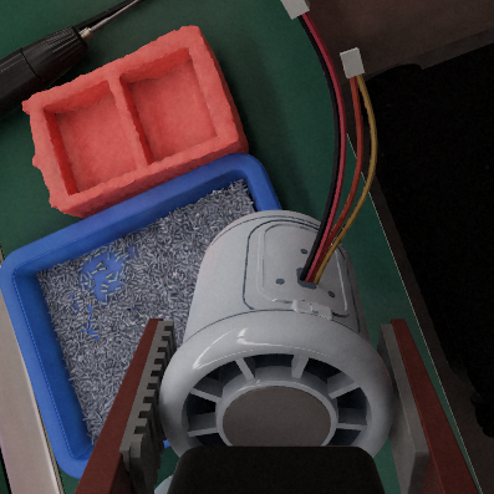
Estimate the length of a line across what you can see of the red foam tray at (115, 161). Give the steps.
True size: about 15.7 cm
Edges: (32, 162), (227, 85)
Apparent size = sqrt((227 - 32)^2 + (162 - 85)^2) = 210 px
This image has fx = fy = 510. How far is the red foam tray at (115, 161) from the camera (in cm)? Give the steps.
Distance from the camera = focal length * true size / apparent size = 510 * 15.7 / 210 = 38.1 cm
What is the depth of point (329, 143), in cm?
39.8
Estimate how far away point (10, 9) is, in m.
0.449
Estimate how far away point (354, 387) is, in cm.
11.6
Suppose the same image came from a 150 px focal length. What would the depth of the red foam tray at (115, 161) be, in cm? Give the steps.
Distance from the camera = focal length * true size / apparent size = 150 * 15.7 / 210 = 11.2 cm
